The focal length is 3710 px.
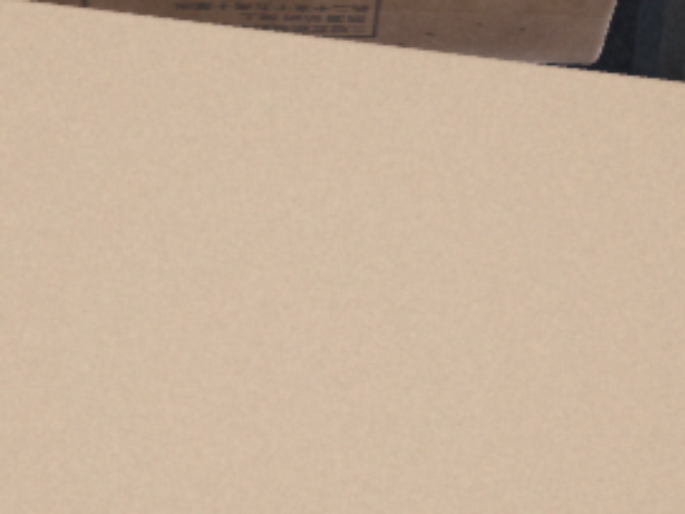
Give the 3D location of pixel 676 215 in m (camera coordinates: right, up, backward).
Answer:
(0.057, 0.007, -0.638)

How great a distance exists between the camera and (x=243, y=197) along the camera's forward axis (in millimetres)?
640

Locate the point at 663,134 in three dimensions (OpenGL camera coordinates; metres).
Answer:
(0.056, 0.021, -0.649)

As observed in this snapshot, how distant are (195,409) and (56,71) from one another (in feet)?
0.252

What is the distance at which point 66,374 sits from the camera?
0.618 m

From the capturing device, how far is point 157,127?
2.130ft

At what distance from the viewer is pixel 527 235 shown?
636 millimetres

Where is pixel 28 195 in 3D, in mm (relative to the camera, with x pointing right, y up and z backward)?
(-54, 11, -640)

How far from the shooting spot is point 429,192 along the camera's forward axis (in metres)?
0.641

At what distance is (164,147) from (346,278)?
42 mm

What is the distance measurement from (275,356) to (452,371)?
1.16 inches

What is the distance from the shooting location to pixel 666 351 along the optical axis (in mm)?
622

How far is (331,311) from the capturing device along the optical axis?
0.626 meters

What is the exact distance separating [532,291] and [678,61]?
114.0 cm

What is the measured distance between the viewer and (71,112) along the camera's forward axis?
25.64 inches

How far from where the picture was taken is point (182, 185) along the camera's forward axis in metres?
0.642

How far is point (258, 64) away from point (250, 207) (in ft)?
0.105

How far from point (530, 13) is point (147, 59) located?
33.0 centimetres
